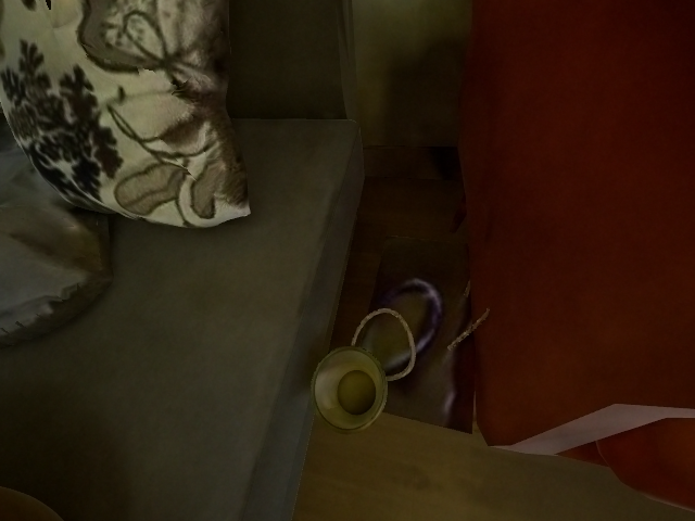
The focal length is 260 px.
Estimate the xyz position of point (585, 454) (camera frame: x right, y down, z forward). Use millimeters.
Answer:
(246, 200, 264)

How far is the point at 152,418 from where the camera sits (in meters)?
0.253

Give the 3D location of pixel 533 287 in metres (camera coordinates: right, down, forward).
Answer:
(0.159, 0.023, 0.218)

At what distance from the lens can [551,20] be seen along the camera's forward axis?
0.707 feet

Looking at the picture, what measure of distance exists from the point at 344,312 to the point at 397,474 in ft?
1.245

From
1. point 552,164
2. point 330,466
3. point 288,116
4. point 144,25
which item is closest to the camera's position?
point 552,164

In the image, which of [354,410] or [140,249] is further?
[140,249]

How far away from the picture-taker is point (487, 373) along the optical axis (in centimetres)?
31.4

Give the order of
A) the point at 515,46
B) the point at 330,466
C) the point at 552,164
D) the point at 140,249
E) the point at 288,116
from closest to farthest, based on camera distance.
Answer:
the point at 552,164 < the point at 515,46 < the point at 140,249 < the point at 288,116 < the point at 330,466

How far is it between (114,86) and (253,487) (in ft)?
1.326

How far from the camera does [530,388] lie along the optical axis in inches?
8.55

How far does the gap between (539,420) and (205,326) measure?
1.115 feet

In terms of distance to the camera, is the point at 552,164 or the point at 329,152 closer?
the point at 552,164

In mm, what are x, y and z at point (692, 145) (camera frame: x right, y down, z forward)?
(149, -50, 111)

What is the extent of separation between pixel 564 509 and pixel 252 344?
68.1 centimetres

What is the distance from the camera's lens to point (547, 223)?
0.666 ft

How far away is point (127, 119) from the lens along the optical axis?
26.3 centimetres

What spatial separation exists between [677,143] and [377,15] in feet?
2.224

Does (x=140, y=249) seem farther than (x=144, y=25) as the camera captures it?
Yes

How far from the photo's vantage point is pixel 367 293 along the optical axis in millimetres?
750

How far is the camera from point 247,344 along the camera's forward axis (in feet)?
0.918

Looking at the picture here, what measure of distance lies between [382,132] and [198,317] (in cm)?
76.2

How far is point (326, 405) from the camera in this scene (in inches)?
11.33
